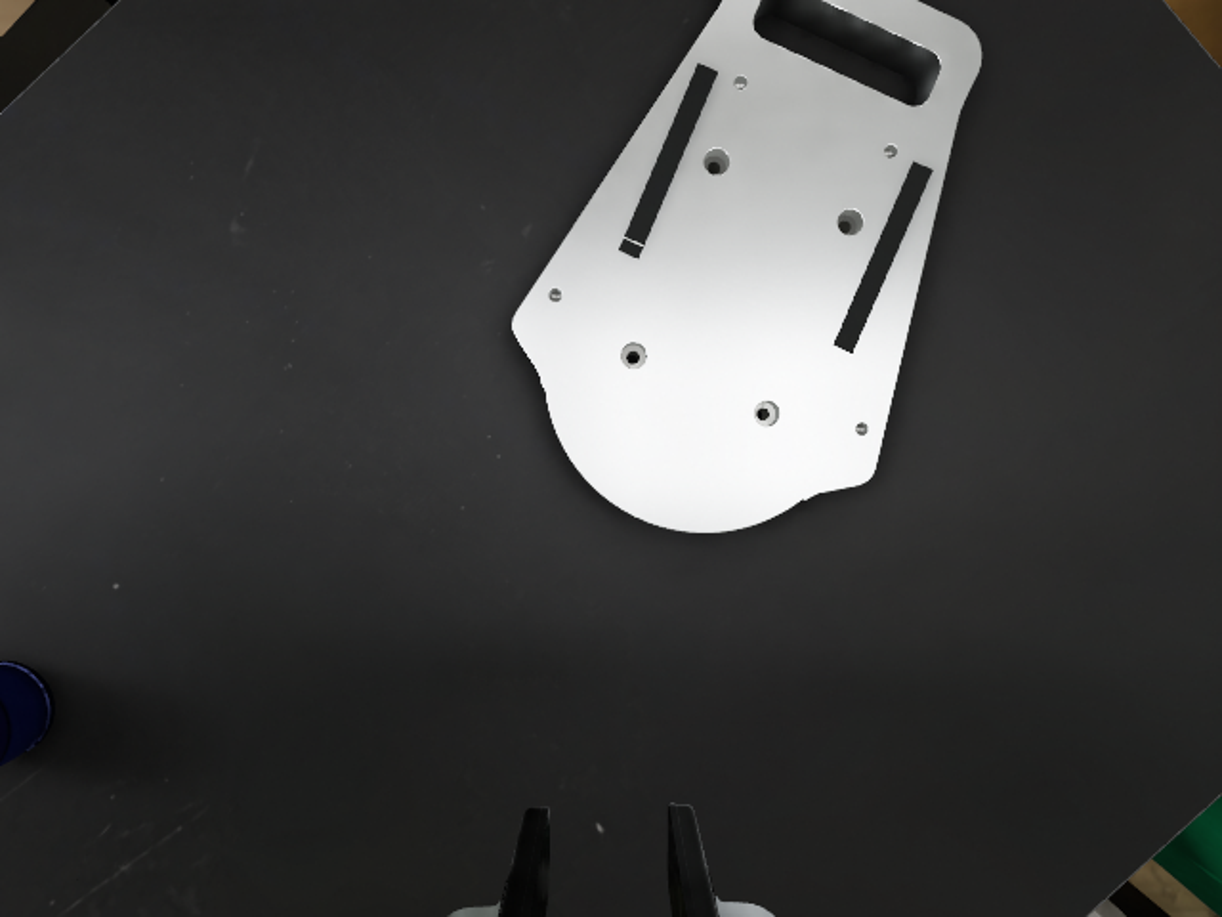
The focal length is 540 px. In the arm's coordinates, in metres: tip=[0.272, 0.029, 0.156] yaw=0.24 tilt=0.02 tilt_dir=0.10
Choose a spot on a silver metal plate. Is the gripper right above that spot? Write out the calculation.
Silver metal plate: at (831, 211)
Spot straight below the gripper: (604, 635)
Gap right in the picture ≈ 0.110 m
Gap up in the picture ≈ 0.212 m
Picture right, in the arm's axes = (cos(yaw), sin(yaw)) = (cos(0.24), sin(0.24)) = (0.971, 0.238)
Picture up, in the arm's axes = (-sin(yaw), cos(yaw)) = (-0.238, 0.971)
Move = gap right × picture right + gap up × picture up = 0.110 × (0.971, 0.238) + 0.212 × (-0.238, 0.971) = (0.056, 0.232) m
Target = tip + move = (0.272, 0.029) + (0.056, 0.232) = (0.328, 0.261) m
Distance to move = √(0.056² + 0.232²) = 0.239 m
Lined up (within 0.02 m)? 0.239 ≥ 0.02, so no
